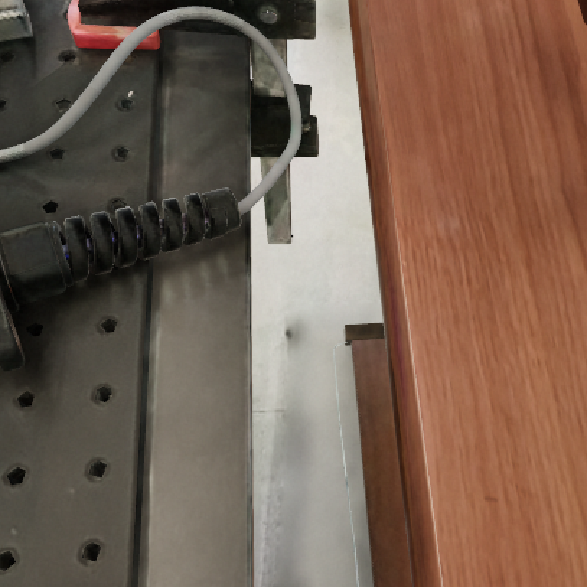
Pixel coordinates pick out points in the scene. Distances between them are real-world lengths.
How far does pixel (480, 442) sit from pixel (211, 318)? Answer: 12.1cm
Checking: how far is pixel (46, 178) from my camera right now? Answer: 29.6cm
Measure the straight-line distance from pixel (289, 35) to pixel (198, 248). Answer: 10.7cm
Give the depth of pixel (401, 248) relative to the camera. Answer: 32.5cm
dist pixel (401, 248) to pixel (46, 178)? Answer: 15.3cm
